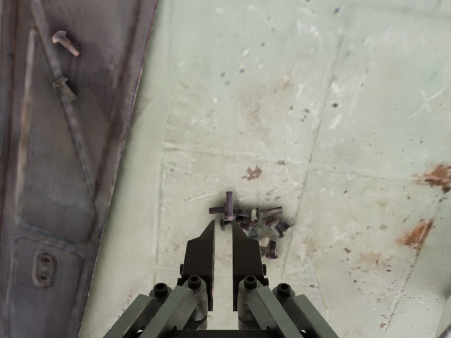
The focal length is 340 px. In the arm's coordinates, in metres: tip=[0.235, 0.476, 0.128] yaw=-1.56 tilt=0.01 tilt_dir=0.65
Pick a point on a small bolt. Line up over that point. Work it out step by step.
Small bolt: at (62, 39)
Spot straight below the gripper: (224, 196)
Error right in the image ≈ -0.087 m
Error up in the image ≈ 0.098 m
Image right, in the arm's axes = (cos(yaw), sin(yaw)) = (cos(-1.56), sin(-1.56)) = (0.011, -1.000)
Image up, in the arm's axes = (-sin(yaw), cos(yaw)) = (1.000, 0.011)
Move = error right · image right + error up · image up = -0.087 · (0.011, -1.000) + 0.098 · (1.000, 0.011) = (0.097, 0.088) m
New position = tip + move = (0.235, 0.476) + (0.097, 0.088) = (0.332, 0.564) m
Distance to move = √(0.097² + 0.088²) = 0.131 m
Lined up before the move (within 0.02 m)? 0.131 ≥ 0.02, so no
